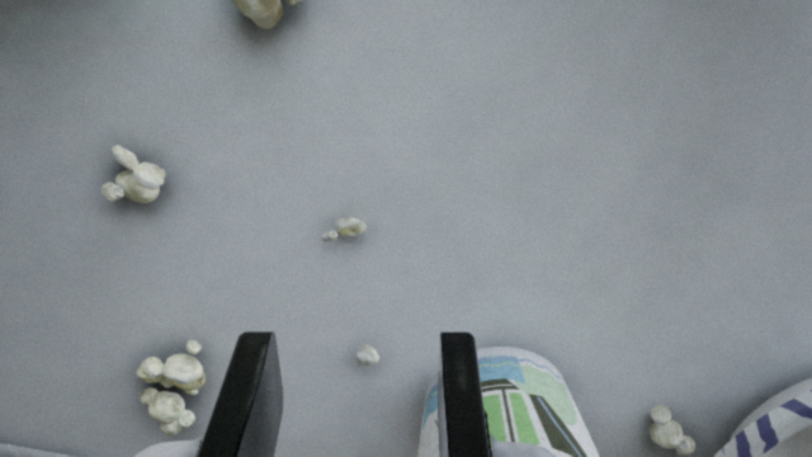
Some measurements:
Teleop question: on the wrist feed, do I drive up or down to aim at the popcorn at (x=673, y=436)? down
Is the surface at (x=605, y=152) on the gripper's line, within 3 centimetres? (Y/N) N
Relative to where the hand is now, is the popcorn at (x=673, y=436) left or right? right
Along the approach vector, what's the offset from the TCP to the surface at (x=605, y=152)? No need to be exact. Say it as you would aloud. ten centimetres
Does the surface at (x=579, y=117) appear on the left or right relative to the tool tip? right
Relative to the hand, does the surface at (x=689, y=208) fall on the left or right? right
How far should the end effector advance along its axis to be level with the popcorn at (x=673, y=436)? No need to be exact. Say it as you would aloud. nine centimetres
